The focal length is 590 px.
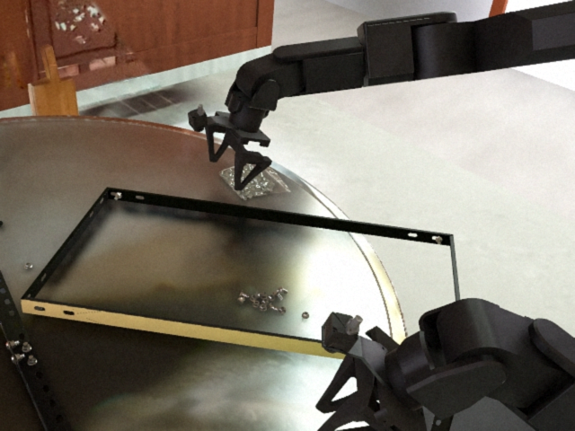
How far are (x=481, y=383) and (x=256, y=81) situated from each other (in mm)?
624

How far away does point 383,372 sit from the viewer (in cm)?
53.1

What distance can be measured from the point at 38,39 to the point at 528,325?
8.325 ft

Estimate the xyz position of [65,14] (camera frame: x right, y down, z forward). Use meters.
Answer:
(-0.972, -0.878, 2.566)

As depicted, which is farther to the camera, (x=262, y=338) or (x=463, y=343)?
(x=262, y=338)

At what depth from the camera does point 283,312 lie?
2.789 feet

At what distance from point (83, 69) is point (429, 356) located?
2598mm

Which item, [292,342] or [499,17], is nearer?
[292,342]

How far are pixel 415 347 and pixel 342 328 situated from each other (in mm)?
71

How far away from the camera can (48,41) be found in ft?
8.443

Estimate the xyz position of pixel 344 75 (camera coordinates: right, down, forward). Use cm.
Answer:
(9.7, -23.8, 99.8)

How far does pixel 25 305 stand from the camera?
31.59 inches

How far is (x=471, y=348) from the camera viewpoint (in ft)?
1.593

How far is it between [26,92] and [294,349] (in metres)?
2.268

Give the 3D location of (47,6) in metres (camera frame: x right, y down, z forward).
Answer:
(-1.022, -0.888, 2.496)

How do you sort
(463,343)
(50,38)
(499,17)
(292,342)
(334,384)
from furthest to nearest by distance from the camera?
(50,38), (499,17), (292,342), (334,384), (463,343)

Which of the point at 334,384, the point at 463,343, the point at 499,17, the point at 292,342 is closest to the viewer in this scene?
the point at 463,343

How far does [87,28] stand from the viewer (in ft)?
8.748

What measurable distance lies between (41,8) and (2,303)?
2.045m

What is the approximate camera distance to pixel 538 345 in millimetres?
504

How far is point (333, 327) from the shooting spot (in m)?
0.503

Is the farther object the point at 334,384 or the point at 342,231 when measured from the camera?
the point at 342,231

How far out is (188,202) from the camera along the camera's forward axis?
3.366 ft
